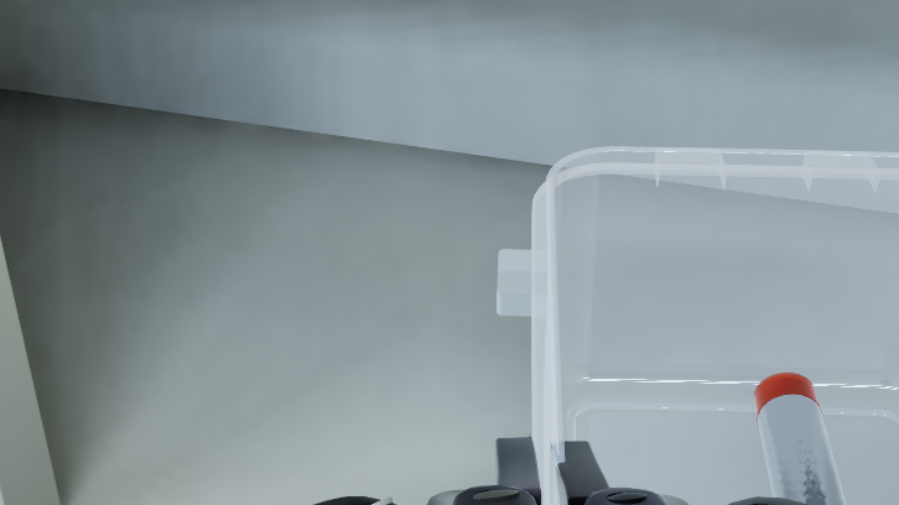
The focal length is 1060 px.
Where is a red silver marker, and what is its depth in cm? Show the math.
Location: (796, 462)
Endpoints: (765, 457), (828, 440)
Size in pixels = √((828 - 765)² + (457 - 440)²) = 65 px
Actual size ≈ 1.6 cm
Depth = focal length × actual size / size in pixels = 1060 × 1.6 / 65 = 26.1 cm
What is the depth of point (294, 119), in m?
0.560
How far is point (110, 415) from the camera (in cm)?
35.0
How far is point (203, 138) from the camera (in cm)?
55.3
